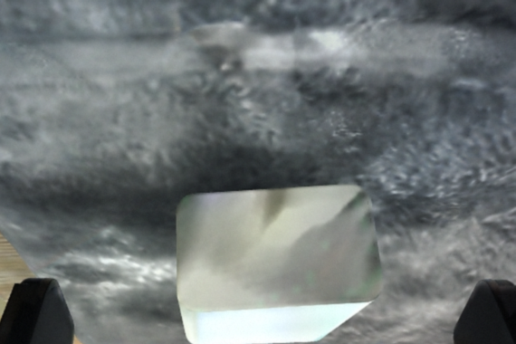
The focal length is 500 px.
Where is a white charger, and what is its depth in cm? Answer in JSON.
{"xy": [230, 258], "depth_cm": 9.2}
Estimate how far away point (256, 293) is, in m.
0.09
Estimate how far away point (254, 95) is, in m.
0.10
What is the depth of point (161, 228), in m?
0.13
